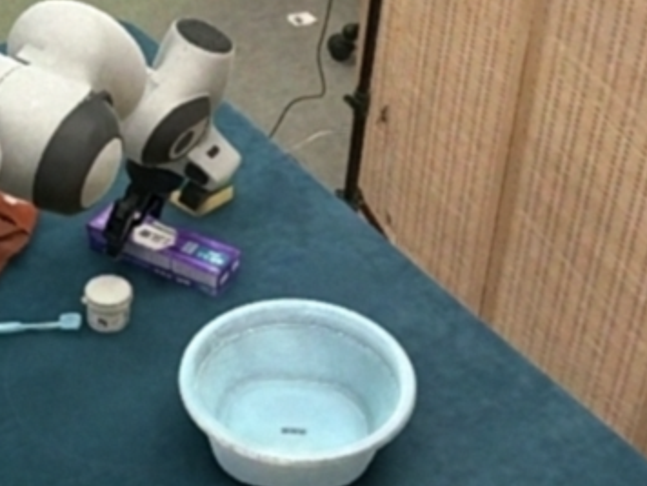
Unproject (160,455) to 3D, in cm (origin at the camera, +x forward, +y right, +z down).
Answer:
(180.1, -17.9, 23.4)

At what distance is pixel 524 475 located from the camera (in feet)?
5.973

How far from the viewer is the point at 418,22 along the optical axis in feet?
9.886

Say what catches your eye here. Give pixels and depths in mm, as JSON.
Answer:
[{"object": "toothbrush", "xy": [69, 323], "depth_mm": 1940}, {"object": "purple toothpaste box", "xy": [166, 243], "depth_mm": 2029}, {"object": "light blue basin", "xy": [300, 377], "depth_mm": 1906}]

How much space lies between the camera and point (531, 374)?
1.955 m

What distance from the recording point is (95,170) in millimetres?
1393

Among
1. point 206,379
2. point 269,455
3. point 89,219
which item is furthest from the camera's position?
point 89,219

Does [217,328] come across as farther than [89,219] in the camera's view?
No

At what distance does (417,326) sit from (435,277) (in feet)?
3.974

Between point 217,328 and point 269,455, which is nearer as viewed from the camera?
point 269,455

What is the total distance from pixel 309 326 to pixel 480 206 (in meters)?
1.167

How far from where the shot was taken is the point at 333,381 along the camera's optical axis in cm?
190.2

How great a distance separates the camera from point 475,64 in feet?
9.478

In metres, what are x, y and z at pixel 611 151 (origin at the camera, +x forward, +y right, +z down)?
(2.590, 0.463, -0.146)

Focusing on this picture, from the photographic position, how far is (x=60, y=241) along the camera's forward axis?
207.8 centimetres

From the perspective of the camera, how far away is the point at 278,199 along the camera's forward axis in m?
2.186

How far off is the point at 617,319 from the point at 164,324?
986 millimetres

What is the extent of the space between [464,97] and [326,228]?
0.877m
